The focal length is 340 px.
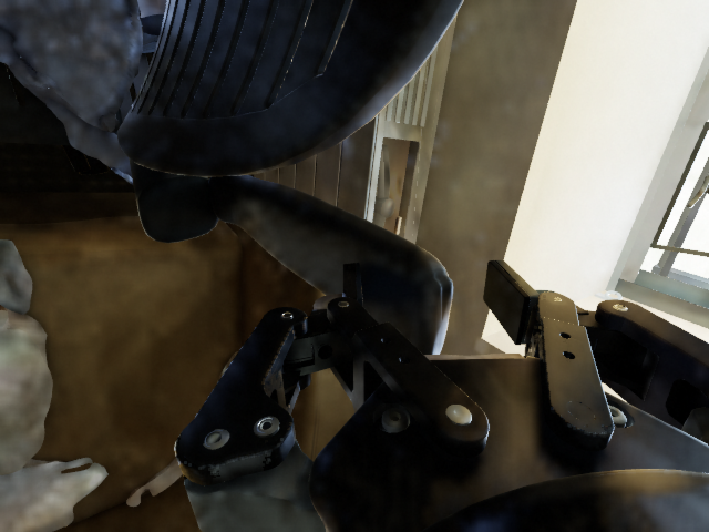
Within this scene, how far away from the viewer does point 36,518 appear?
1.651ft

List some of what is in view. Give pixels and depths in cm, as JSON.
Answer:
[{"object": "white cloth", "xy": [175, 473], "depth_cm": 66.3}]

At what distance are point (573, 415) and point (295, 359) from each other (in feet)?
0.258

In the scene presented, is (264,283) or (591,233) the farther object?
(591,233)

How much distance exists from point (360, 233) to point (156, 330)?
1.650ft

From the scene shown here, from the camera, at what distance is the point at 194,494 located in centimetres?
6.7

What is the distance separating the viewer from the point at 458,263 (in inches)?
21.61

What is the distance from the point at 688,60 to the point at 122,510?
4.261ft

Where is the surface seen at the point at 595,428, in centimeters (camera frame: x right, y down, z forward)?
(4.7, 3.1, 6.7)

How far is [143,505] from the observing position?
0.650 metres

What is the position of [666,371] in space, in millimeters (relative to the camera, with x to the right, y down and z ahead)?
(89, 30, 97)

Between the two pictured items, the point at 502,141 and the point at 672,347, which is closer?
the point at 672,347

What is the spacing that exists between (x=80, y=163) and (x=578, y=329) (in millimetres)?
895

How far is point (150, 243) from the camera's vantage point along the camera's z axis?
0.529m

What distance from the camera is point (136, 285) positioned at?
19.96 inches

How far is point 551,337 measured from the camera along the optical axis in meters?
0.093

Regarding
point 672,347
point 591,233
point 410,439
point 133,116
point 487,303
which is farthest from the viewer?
point 591,233

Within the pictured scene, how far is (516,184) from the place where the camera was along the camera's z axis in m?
0.456
